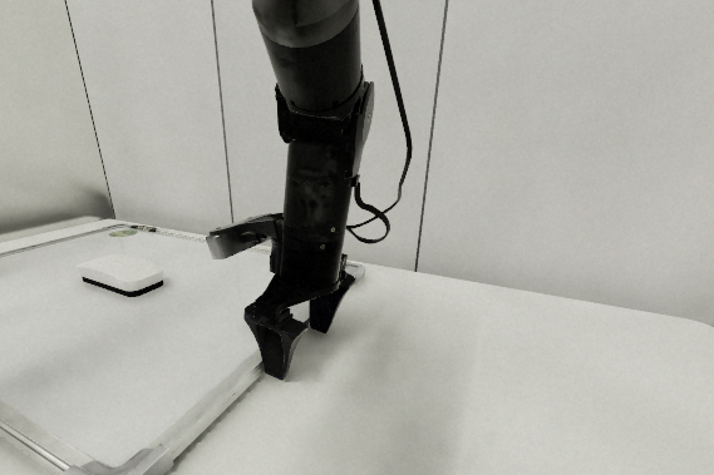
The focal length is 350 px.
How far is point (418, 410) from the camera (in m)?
0.304
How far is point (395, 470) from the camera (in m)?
0.251
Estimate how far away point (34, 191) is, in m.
0.761
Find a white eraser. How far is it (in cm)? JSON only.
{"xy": [123, 278], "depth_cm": 45.8}
